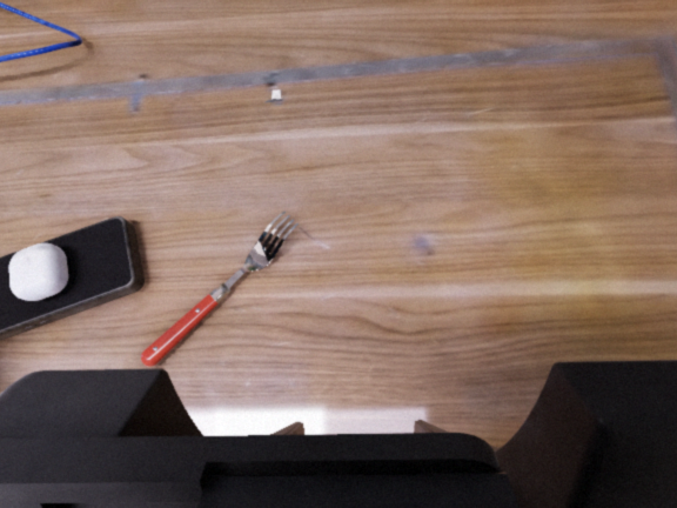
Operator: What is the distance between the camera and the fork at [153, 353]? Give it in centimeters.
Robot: ~37.3 cm
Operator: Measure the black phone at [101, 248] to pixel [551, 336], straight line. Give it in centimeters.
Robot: ~42.9 cm
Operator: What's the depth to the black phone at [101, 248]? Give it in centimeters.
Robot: ~40.4 cm
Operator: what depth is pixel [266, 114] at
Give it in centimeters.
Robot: ~45.3 cm
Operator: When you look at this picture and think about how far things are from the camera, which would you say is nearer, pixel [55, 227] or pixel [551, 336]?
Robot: pixel [551, 336]
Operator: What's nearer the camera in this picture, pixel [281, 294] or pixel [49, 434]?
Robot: pixel [49, 434]
